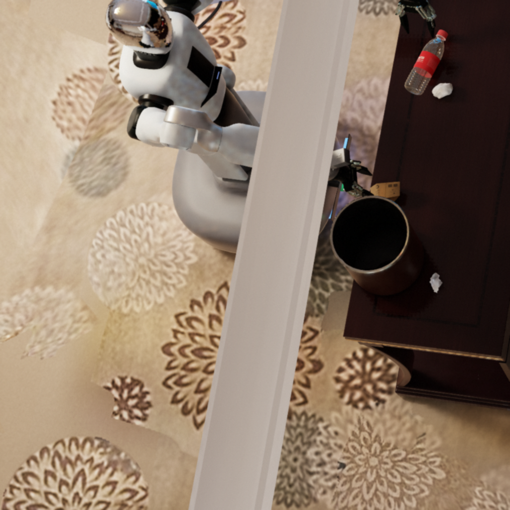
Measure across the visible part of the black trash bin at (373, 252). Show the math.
True size ≈ 21.8 cm
Edges: (347, 270), (408, 220)
Size in the image = sqrt((408 - 347)^2 + (270 - 220)^2) = 79 px
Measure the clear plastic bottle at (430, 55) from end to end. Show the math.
True size ≈ 19.4 cm
Edges: (411, 93), (441, 35)
Size in the image = sqrt((441 - 411)^2 + (93 - 35)^2) = 65 px
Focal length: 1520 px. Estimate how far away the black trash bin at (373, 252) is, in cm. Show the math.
Distance from the camera = focal length * true size / size in the image = 1520 * 21.8 / 79 = 419.4 cm
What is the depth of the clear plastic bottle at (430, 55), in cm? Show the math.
Distance from the camera = focal length * true size / size in the image = 1520 * 19.4 / 65 = 453.7 cm
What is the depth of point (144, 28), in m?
4.173
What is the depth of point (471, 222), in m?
4.398
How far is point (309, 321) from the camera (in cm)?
531.8
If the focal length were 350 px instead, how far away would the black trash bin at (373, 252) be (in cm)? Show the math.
Distance from the camera = focal length * true size / size in the image = 350 * 21.8 / 79 = 96.6 cm
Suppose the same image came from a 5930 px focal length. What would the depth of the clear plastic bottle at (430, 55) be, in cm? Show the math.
Distance from the camera = focal length * true size / size in the image = 5930 * 19.4 / 65 = 1769.9 cm
